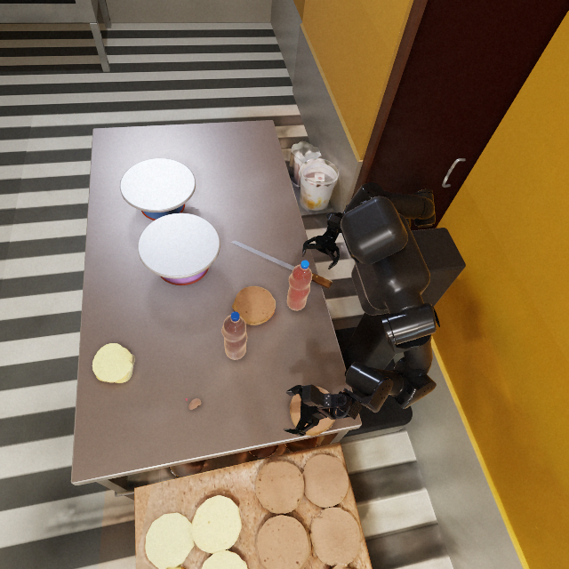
the brown cake at (284, 534) observed depth: 1.29 m.
farther from viewpoint the white purple turntable at (197, 244) vs the spot at pixel (178, 145): The spot at pixel (178, 145).
the yellow cake at (207, 530) camera distance: 1.28 m.
depth to the white blue turntable at (155, 200): 1.72 m.
the spot at pixel (532, 428) depth estimate: 1.41 m.
range to the spot at pixel (540, 504): 1.42 m.
